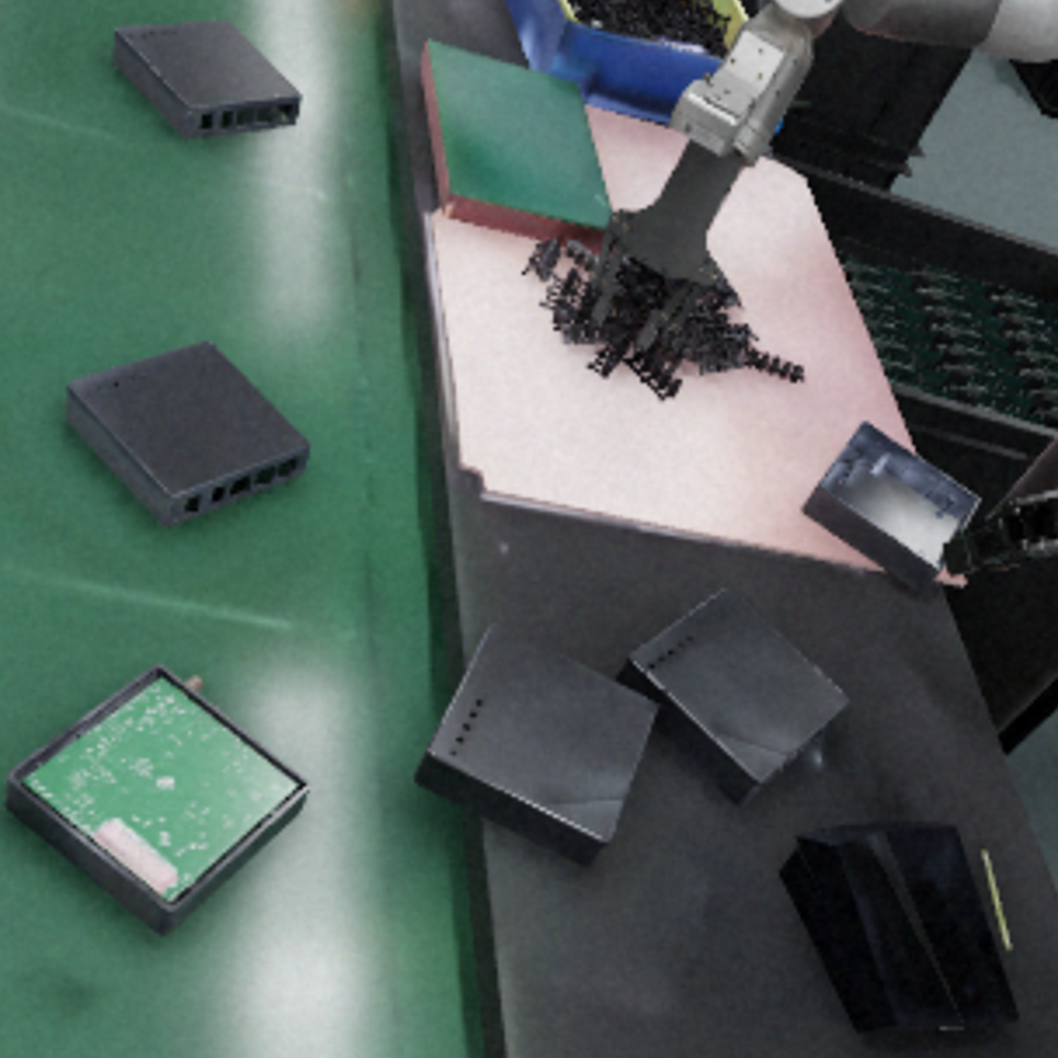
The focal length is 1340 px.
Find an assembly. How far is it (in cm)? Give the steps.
Position in the image: (36, 819)
Opposite edges: (70, 723), (243, 866)
Span in the image = √((243 - 70)² + (866 - 723)²) = 224 px
True span ≈ 11.6 cm
Distance = focal length · true span / span in the image = 1340 · 11.6 / 224 = 69.4 cm
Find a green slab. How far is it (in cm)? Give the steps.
Position in the image: (520, 168)
Opposite edges: (428, 126), (601, 169)
Span in the image = √((601 - 428)² + (169 - 126)²) = 178 px
True span ≈ 15.0 cm
Distance = focal length · true span / span in the image = 1340 · 15.0 / 178 = 112.9 cm
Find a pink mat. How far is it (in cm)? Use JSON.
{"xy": [530, 433], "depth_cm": 93.3}
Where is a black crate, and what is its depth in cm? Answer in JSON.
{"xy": [990, 252], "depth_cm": 180.7}
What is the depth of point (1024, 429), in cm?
150.7
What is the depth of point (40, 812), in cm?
66.5
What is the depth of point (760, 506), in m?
0.978
